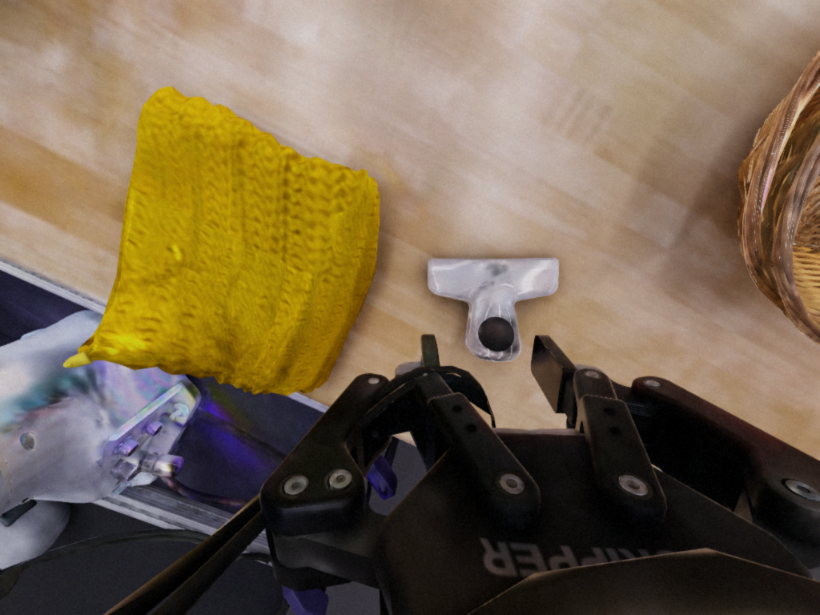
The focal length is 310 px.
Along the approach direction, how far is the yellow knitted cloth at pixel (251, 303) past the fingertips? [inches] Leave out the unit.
0.9

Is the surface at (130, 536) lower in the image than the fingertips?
yes

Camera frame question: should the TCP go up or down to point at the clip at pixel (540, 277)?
up

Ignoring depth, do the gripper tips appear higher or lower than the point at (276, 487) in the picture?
higher

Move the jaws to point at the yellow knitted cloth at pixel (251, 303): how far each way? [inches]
left: 5.4 and up: 0.7

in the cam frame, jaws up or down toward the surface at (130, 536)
down

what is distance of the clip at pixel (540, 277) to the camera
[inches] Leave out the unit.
8.2

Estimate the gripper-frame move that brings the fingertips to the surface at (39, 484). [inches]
left: 12.9, down: 5.2 and forward: 0.9

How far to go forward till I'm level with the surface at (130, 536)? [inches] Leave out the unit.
2.3

